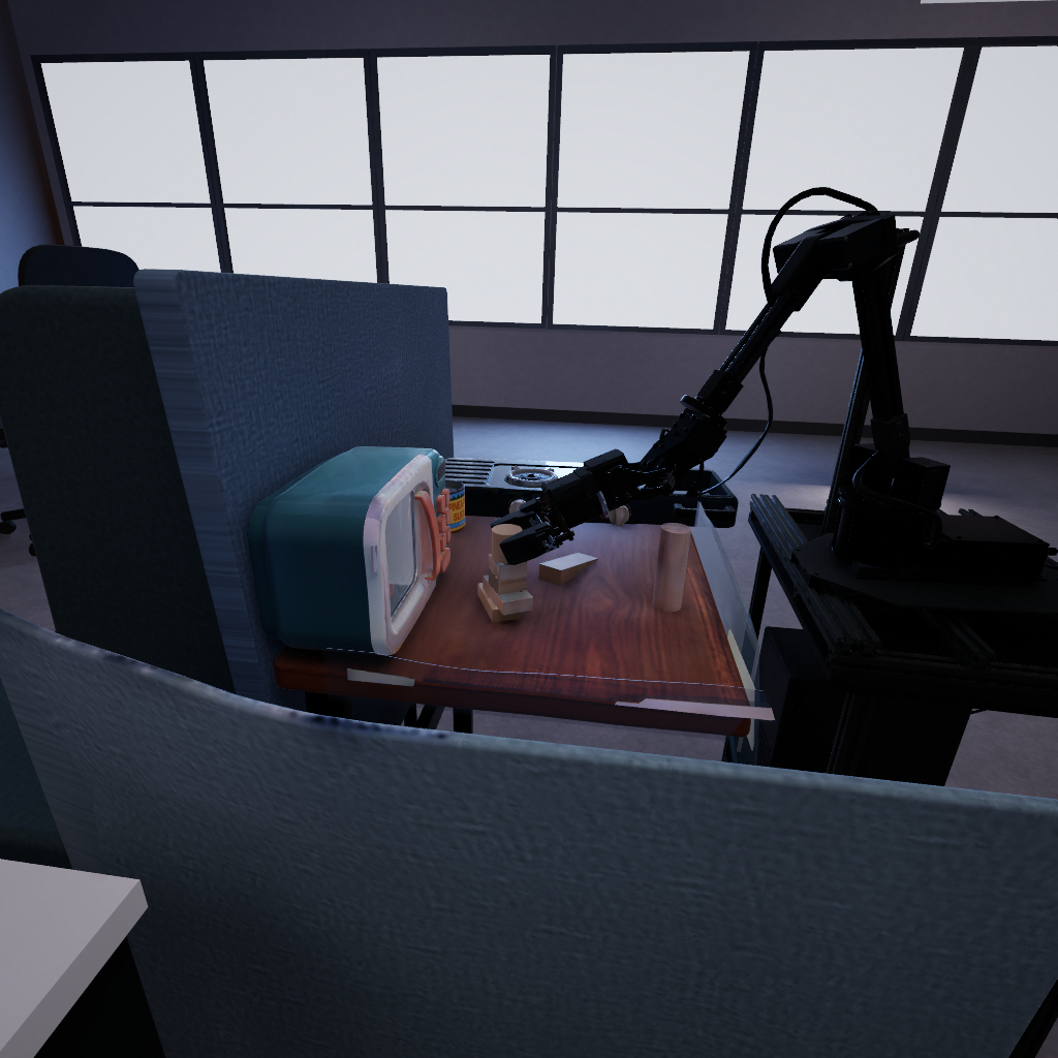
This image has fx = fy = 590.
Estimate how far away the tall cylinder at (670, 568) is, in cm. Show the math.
Actual size ~ 9.3 cm
Endpoints: (665, 611), (677, 522)
Size in the image = sqrt((677 - 665)**2 + (611 - 522)**2) = 90 px
Distance = focal length * actual size / size in the image = 590 * 9.3 / 90 = 61.0 cm
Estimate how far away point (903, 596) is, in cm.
61.6
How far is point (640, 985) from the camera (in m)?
0.339
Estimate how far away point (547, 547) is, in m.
0.541
